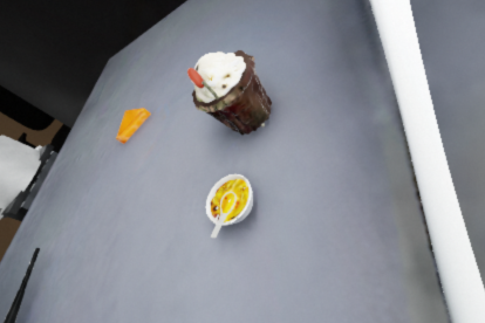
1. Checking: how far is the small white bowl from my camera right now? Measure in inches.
approx. 7.9 in
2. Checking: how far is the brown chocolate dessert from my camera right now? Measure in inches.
approx. 7.8 in
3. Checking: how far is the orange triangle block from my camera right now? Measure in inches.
approx. 15.3 in
